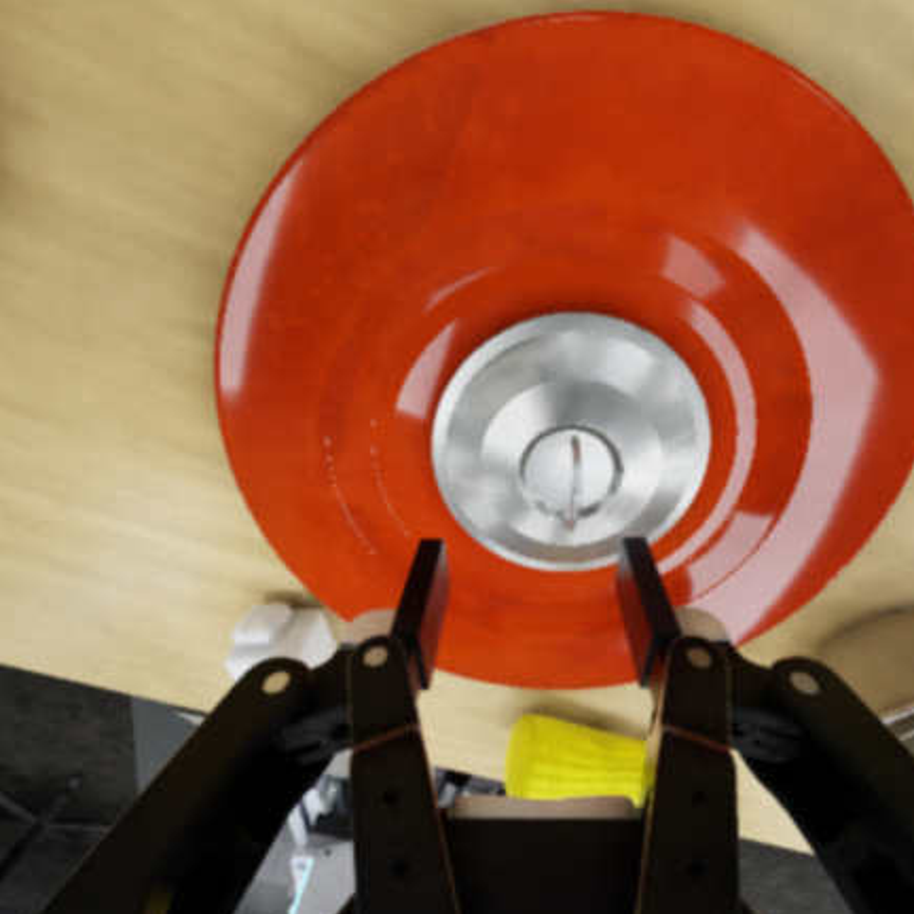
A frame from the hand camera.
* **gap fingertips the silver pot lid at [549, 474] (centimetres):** 4.2
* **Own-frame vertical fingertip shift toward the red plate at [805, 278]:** up
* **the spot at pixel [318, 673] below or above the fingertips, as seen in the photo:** below
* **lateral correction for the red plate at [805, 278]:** right
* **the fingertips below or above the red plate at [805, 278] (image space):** below
